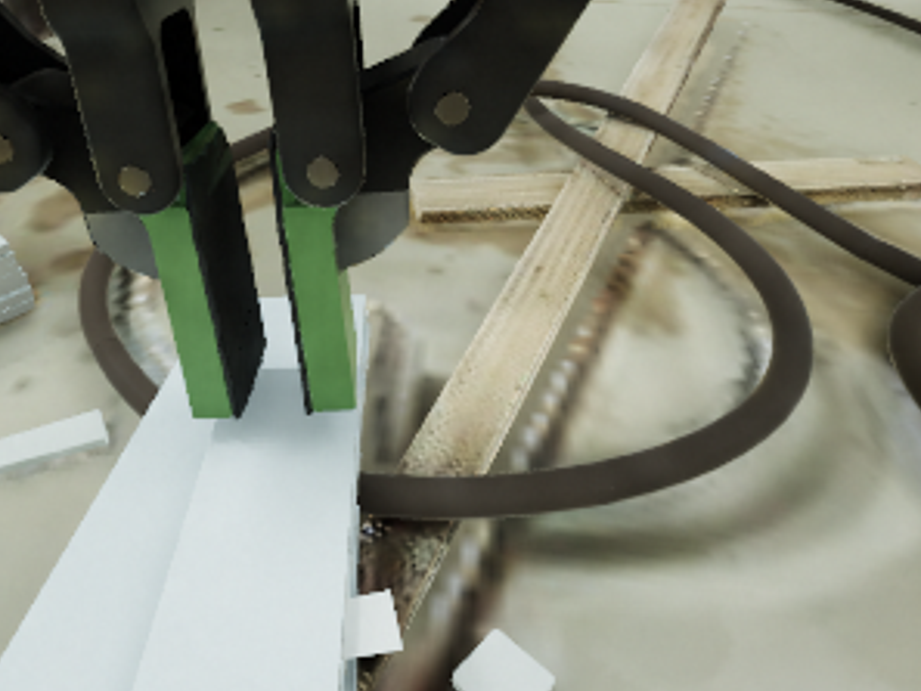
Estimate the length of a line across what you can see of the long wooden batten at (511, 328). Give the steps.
True size ≈ 1.7 cm
Edges: (487, 314), (548, 350)
Size in the image = √((548 - 487)² + (350 - 314)²) = 71 px
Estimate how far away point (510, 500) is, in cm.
11.9
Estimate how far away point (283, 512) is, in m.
0.113
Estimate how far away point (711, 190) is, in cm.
23.5
